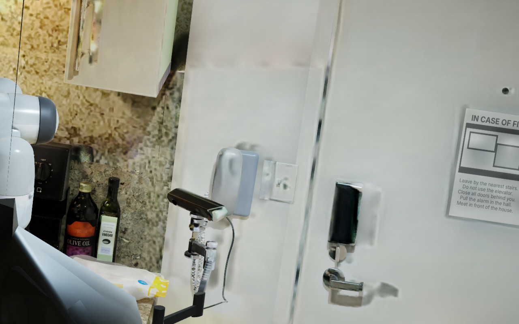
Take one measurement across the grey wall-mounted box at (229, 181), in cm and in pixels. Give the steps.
Real span ~ 7.3 cm
Endpoints: (213, 179), (239, 183)
Apparent span = sqrt((239 - 213)**2 + (183 - 179)**2) = 26 px
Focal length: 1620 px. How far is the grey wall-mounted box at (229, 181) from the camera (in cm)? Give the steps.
Distance = focal length * real span / apparent span = 1620 * 7.3 / 26 = 454.8 cm
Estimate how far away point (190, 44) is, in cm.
437.0
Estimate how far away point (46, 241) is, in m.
4.432
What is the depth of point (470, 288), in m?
4.502
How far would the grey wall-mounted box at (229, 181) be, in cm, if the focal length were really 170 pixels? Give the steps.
Distance = focal length * real span / apparent span = 170 * 7.3 / 26 = 47.7 cm
